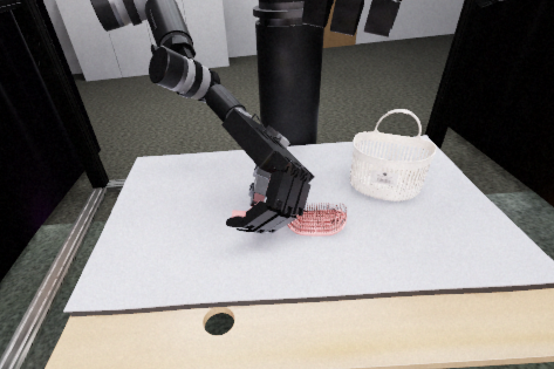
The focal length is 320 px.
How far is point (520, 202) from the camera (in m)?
1.666
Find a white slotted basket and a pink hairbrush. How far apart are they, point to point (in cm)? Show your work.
White slotted basket: pixel (384, 182), depth ≈ 64.7 cm
Pink hairbrush: pixel (316, 227), depth ≈ 61.4 cm
Difference in the image plane ≈ 17.0 cm
Depth difference = 64.7 − 61.4 = 3.3 cm
Distance = √(difference in the image plane² + depth difference²) = √(17.0² + 3.3²) = 17.3 cm
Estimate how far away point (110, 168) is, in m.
2.250
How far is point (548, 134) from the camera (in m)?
1.524
